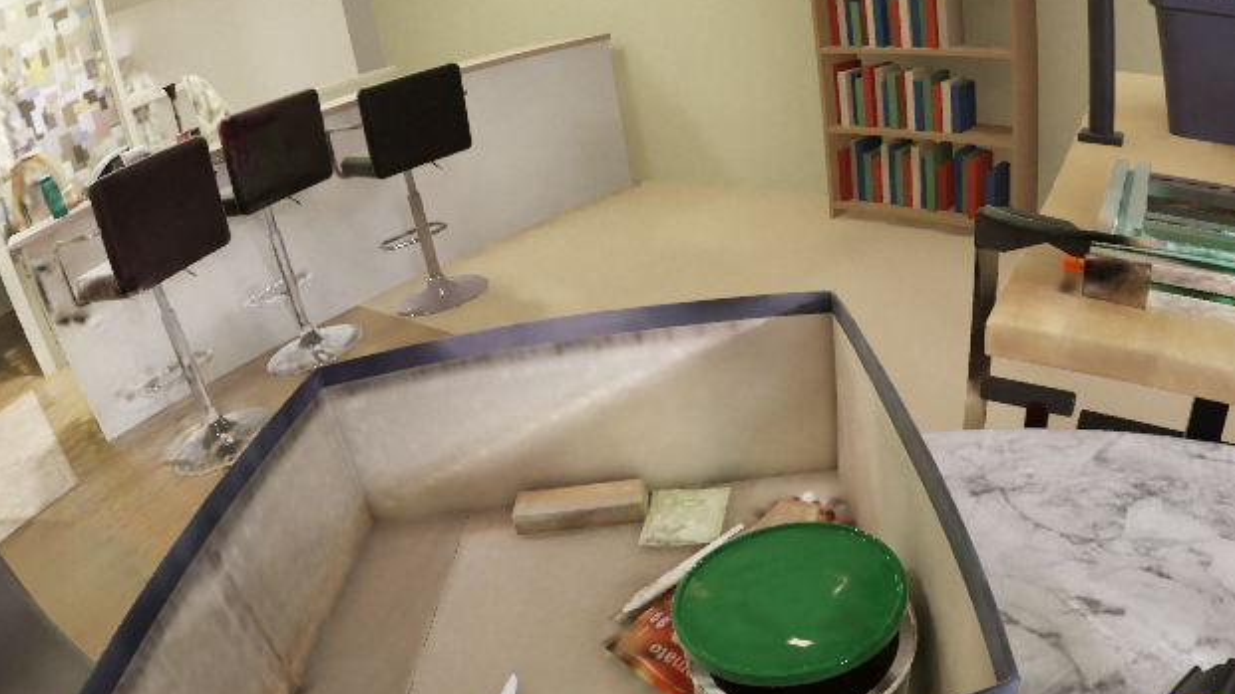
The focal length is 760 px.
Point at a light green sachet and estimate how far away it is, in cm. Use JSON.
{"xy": [685, 506], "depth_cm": 43.1}
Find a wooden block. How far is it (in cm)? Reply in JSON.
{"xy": [595, 508], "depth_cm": 42.9}
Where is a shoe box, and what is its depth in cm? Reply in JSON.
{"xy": [356, 639], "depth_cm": 38.0}
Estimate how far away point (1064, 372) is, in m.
1.817
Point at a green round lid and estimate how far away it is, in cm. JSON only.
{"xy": [768, 579], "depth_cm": 28.2}
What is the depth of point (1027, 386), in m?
0.583
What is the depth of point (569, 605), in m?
0.384
